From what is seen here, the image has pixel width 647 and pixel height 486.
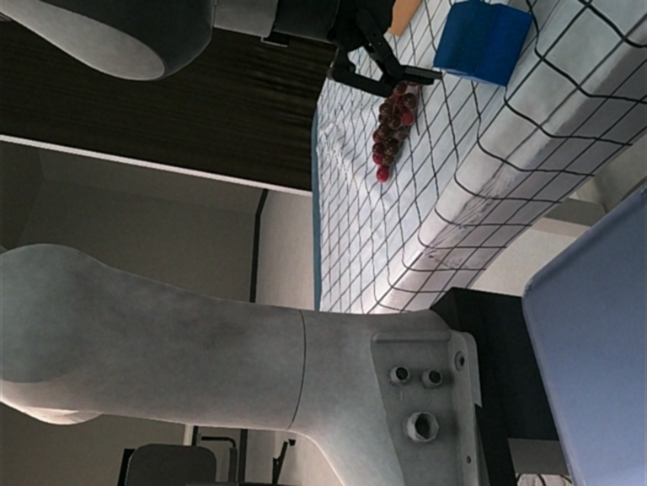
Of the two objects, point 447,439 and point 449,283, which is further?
point 449,283

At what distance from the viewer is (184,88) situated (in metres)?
1.50

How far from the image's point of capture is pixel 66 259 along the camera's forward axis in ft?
1.08

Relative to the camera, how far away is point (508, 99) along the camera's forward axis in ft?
1.46

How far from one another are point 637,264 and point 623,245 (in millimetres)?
15

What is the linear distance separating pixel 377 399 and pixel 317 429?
2.43 inches

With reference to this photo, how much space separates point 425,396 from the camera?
1.384ft

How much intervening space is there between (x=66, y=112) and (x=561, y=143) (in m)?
1.46

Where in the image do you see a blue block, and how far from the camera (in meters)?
(472, 43), 0.443 meters

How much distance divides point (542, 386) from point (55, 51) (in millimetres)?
1491

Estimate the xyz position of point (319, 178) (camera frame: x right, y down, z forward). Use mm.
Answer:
(-9, -147, 1138)

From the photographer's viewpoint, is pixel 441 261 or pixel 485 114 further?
pixel 441 261

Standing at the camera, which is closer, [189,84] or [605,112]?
[605,112]

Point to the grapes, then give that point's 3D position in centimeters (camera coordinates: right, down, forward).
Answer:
[390,134], at (9.3, -15.0, 69.4)

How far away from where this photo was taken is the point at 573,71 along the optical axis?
16.04 inches

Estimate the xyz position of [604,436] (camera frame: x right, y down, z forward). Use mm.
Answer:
(160, 110, 285)

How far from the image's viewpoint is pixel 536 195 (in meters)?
0.54

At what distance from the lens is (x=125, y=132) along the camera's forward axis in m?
1.55

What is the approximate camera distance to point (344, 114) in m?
1.03
